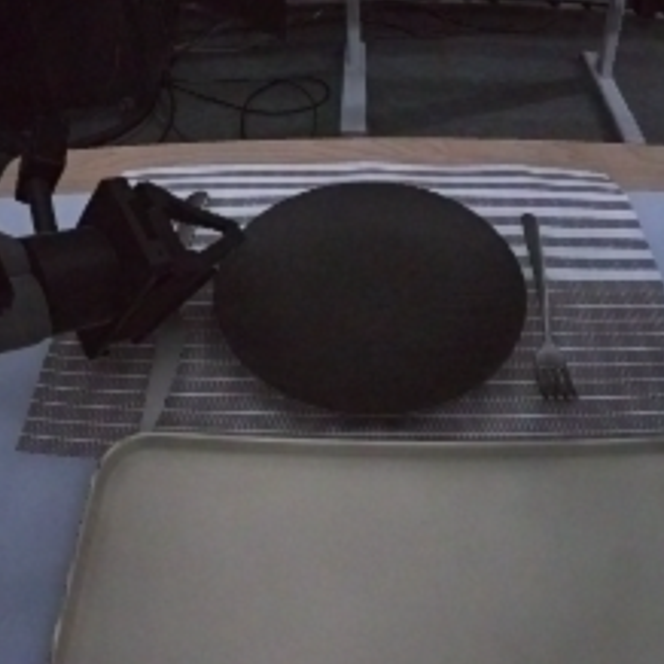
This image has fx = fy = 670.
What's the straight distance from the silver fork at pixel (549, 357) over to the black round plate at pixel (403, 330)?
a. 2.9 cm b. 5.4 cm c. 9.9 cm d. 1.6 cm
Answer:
c. 9.9 cm
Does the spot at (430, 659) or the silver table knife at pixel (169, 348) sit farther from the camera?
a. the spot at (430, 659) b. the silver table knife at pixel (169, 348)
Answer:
b. the silver table knife at pixel (169, 348)
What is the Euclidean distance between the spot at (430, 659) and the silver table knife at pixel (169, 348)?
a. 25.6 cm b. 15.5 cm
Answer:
a. 25.6 cm
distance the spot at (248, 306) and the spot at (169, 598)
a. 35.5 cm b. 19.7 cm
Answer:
b. 19.7 cm
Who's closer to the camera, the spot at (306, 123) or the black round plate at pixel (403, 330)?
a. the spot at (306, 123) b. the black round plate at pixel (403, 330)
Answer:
b. the black round plate at pixel (403, 330)
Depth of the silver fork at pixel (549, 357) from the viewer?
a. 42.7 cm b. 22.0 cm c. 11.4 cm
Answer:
a. 42.7 cm
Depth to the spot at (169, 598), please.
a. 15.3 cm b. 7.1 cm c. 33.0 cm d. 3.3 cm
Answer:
c. 33.0 cm
